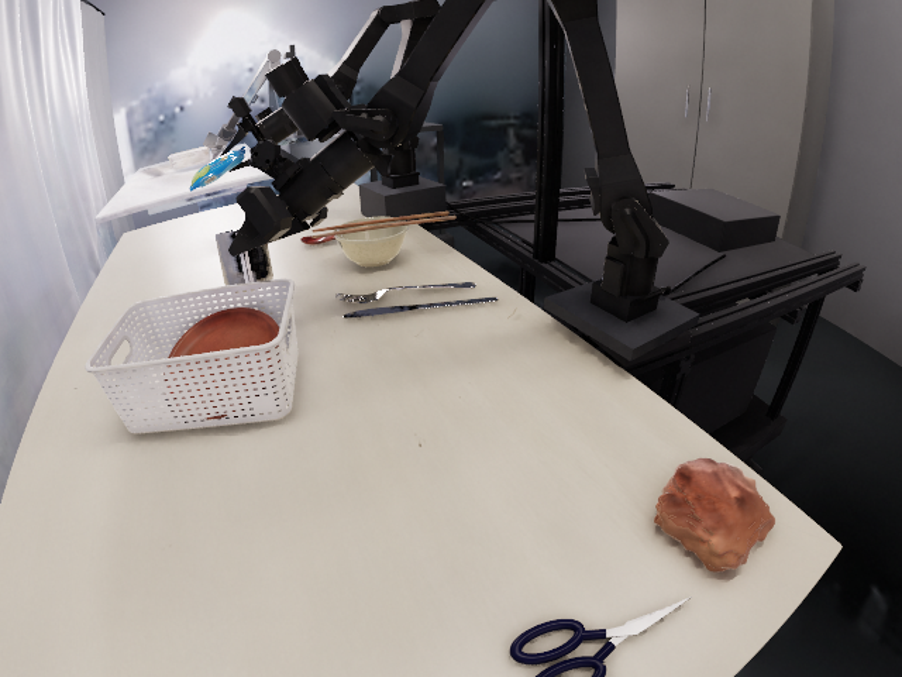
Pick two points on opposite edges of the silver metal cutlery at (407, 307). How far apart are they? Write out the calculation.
Real span ≈ 20.8 cm
Edges: (344, 315), (497, 298)
Span in the image = √((497 − 344)² + (315 − 298)²) = 154 px
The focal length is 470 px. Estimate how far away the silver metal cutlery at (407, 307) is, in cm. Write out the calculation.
Depth = focal length × real span / span in the image = 470 × 20.8 / 154 = 63.5 cm
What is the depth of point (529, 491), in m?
0.361
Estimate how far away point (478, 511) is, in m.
0.346
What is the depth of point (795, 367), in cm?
100.0
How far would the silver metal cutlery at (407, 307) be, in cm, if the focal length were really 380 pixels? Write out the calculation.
Depth = focal length × real span / span in the image = 380 × 20.8 / 154 = 51.3 cm
